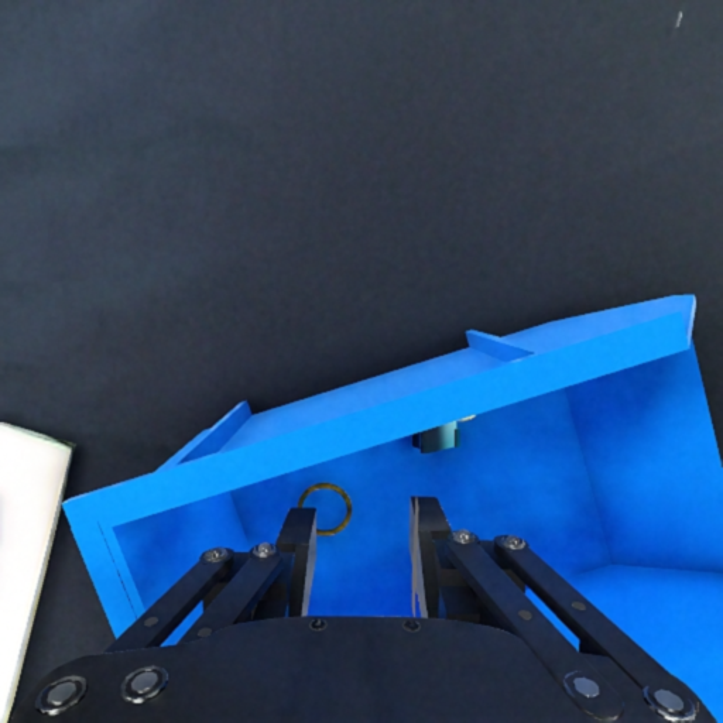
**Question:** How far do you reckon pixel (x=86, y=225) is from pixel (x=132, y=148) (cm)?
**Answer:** 3 centimetres

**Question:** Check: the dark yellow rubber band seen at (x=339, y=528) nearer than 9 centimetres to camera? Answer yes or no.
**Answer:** No

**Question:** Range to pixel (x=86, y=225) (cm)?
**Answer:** 18 centimetres

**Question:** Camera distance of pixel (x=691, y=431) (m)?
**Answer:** 0.16 metres

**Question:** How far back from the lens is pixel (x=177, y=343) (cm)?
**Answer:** 18 centimetres

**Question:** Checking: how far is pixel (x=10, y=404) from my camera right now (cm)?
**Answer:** 19 centimetres

